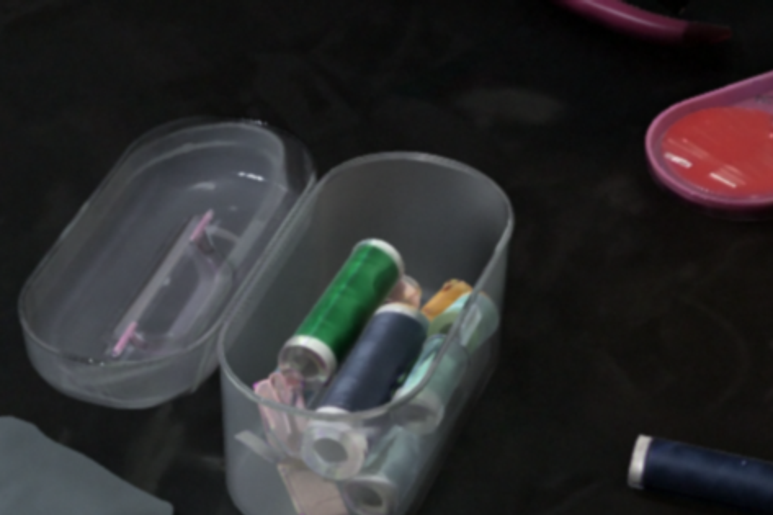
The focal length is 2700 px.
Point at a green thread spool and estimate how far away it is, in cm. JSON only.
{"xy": [340, 332], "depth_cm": 83.9}
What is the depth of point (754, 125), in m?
0.953
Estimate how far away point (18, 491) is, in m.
0.812
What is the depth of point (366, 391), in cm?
81.3
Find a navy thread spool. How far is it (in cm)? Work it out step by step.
Pixel: (659, 465)
Opposite edges: (717, 506), (729, 452)
Apparent span = √((729 - 717)² + (506 - 452)²) = 55 px
Actual span ≈ 1.7 cm
Distance from the camera = focal length × actual span / apparent span = 2700 × 1.7 / 55 = 83.5 cm
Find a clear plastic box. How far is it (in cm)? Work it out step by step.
Pixel: (177, 257)
Opposite edges: (108, 171), (468, 415)
Apparent span = √((468 - 108)² + (415 - 171)²) = 435 px
Actual span ≈ 14.3 cm
Distance from the camera = focal length × actual span / apparent span = 2700 × 14.3 / 435 = 88.8 cm
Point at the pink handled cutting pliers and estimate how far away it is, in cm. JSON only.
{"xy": [654, 31], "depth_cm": 99.7}
